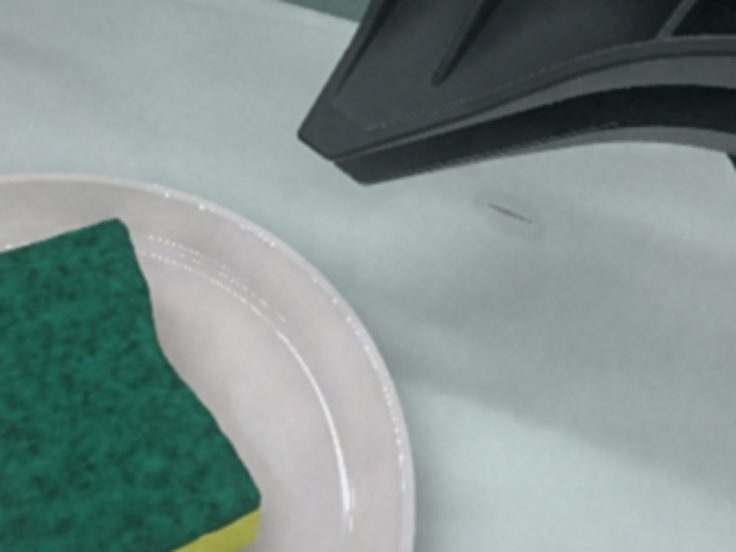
Question: Point (203, 530) — depth?
(a) 6 cm
(b) 12 cm
(c) 8 cm
(d) 17 cm
Answer: d

Question: What depth does the camera see point (101, 35) at?
(a) 19 cm
(b) 12 cm
(c) 7 cm
(d) 31 cm
Answer: d

Question: Determine the additional camera distance of point (716, 228) over point (614, 69).
(a) 13 cm
(b) 7 cm
Answer: a

Question: Okay, point (505, 412) versus point (580, 12): which one's closer to the camera?
(a) point (580, 12)
(b) point (505, 412)
Answer: a

Question: What's the range from the camera to point (44, 314)?
(a) 9 cm
(b) 19 cm
(c) 4 cm
Answer: b

